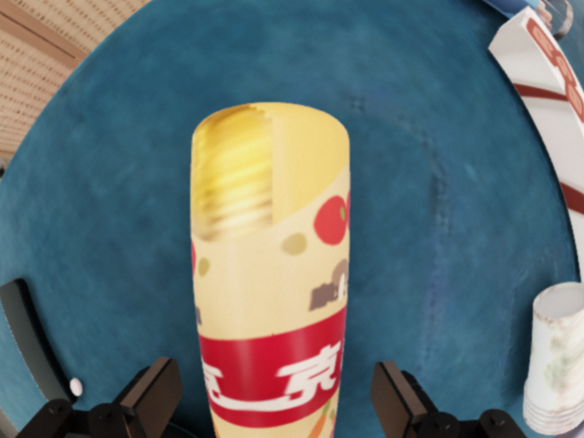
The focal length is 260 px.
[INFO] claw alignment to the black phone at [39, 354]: 0.19 m left, 0.03 m down
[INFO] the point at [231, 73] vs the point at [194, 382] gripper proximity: The point at [194, 382]
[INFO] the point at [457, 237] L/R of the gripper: Right
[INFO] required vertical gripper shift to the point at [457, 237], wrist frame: 0.06 m up
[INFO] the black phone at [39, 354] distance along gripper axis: 0.02 m
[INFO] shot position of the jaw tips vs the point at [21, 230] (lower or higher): Lower
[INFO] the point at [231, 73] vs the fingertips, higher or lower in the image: Higher
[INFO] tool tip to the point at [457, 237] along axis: 0.03 m
